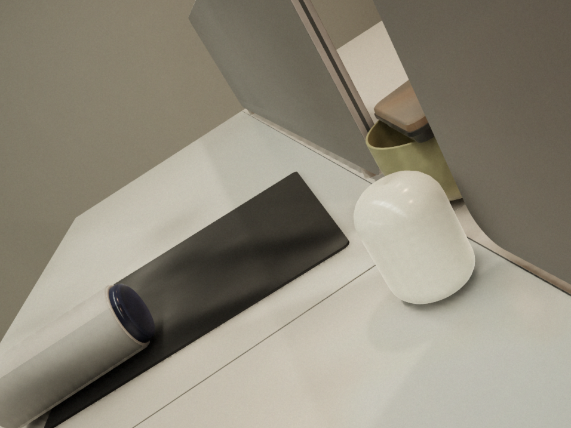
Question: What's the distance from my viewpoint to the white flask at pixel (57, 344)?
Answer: 56 centimetres

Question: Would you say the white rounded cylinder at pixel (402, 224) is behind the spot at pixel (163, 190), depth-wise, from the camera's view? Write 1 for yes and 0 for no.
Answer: 0

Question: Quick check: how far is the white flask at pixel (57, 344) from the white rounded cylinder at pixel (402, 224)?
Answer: 41 centimetres

